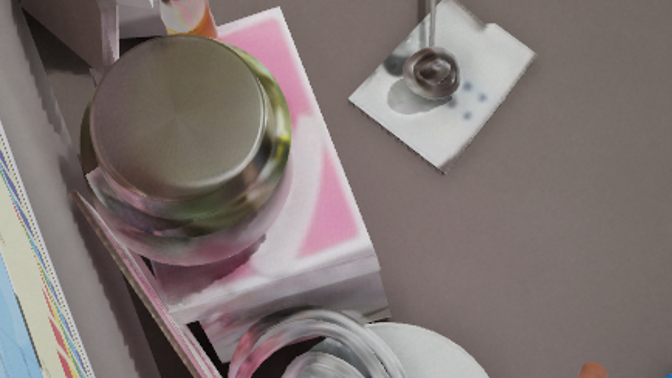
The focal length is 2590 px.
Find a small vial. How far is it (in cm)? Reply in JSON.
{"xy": [197, 19], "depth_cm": 84.9}
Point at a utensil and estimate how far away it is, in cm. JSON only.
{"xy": [420, 75], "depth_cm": 93.3}
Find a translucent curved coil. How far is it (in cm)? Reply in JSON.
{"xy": [243, 355], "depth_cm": 87.3}
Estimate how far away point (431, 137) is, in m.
0.939
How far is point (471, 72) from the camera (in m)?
0.945
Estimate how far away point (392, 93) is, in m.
0.946
